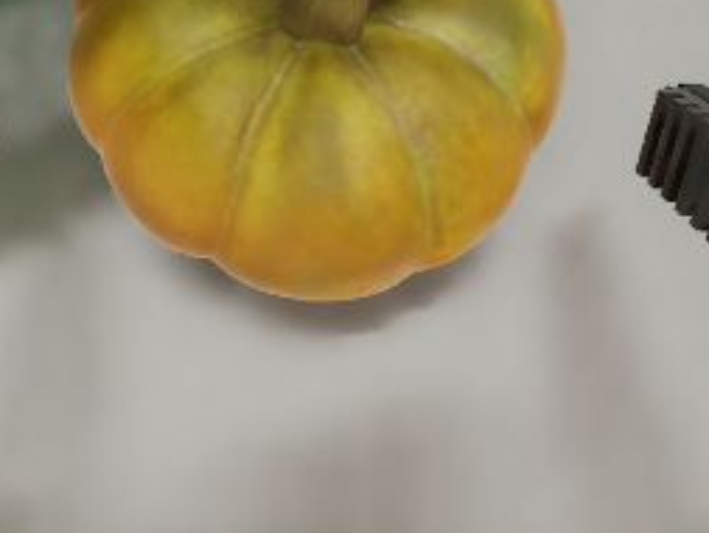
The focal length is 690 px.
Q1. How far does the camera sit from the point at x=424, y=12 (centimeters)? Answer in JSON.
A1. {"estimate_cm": 9.2}

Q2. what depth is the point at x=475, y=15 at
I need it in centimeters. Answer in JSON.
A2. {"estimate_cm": 9.2}

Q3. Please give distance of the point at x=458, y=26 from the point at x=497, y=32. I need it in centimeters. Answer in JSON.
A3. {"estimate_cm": 0.5}

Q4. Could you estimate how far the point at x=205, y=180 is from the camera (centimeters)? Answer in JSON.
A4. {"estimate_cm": 9.0}

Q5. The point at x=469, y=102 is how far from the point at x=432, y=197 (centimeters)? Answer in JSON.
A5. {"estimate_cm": 1.3}

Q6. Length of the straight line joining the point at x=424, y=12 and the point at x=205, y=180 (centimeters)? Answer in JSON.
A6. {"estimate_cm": 3.7}

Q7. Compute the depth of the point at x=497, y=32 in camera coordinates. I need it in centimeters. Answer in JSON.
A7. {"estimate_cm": 9.3}

